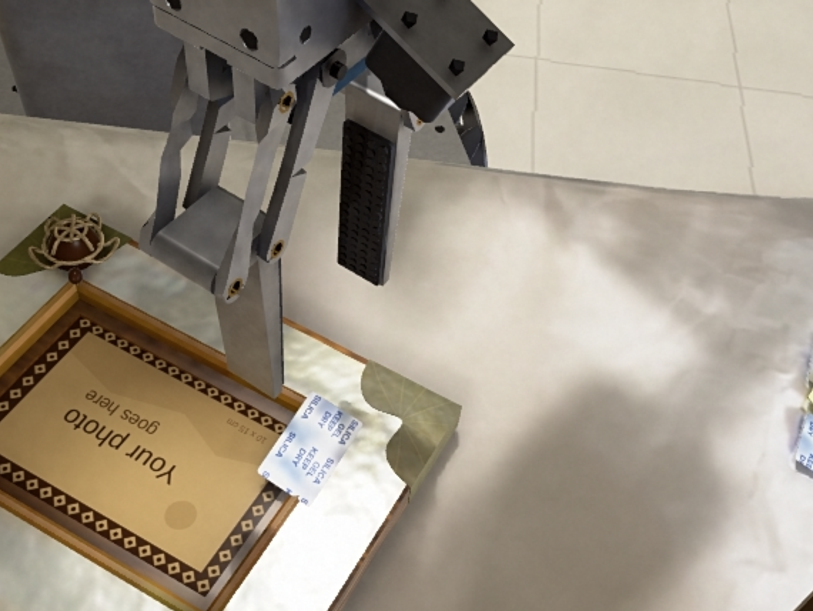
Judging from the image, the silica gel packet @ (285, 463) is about 4.3cm long.
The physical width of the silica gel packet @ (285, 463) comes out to 2.7cm.
